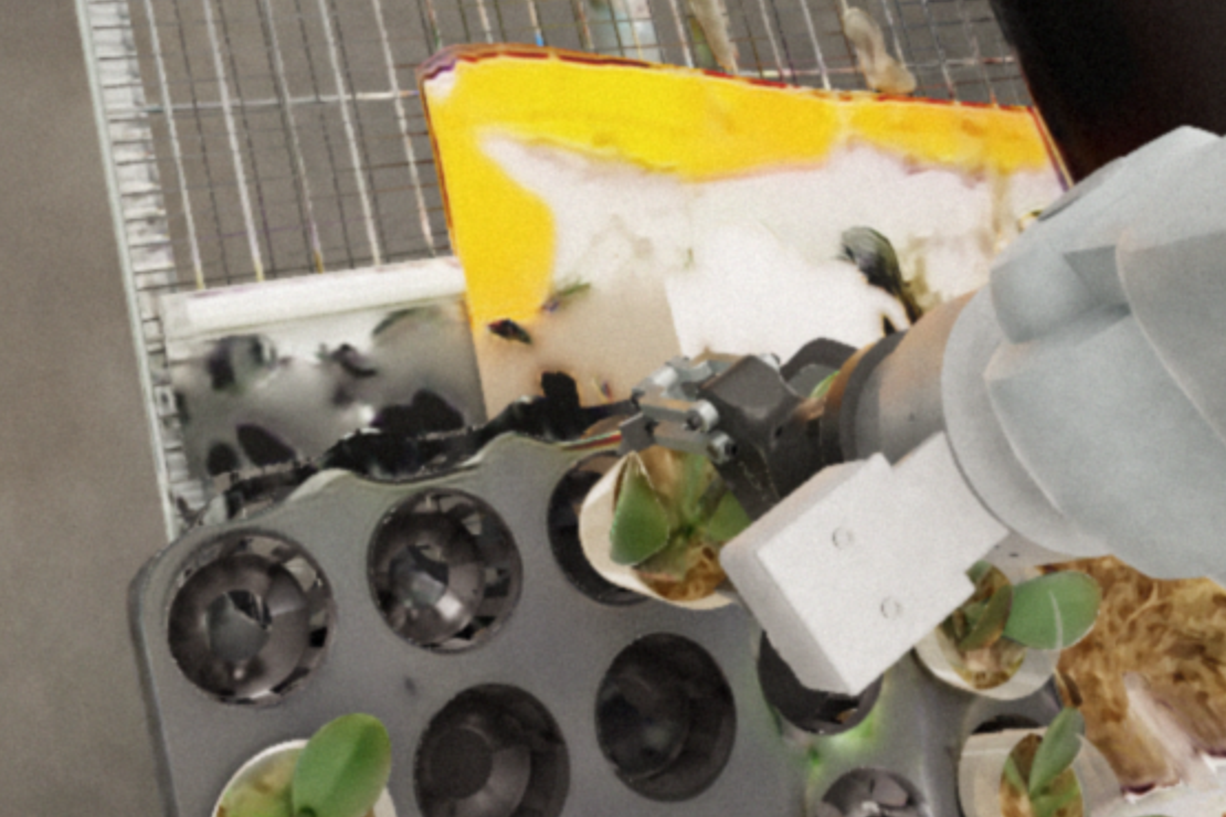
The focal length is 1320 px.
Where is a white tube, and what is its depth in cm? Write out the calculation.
Position in the image: (182, 323)
Opposite edges: (163, 321), (463, 275)
Size in pixels = √((463 - 163)² + (321 - 275)²) = 304 px
True size ≈ 16.3 cm
Distance from the camera = focal length · true size / size in pixels = 1320 · 16.3 / 304 = 70.8 cm
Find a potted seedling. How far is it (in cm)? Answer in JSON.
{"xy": [325, 791], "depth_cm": 53.9}
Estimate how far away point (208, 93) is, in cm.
135.0
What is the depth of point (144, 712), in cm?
55.7
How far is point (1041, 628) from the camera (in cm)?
68.4
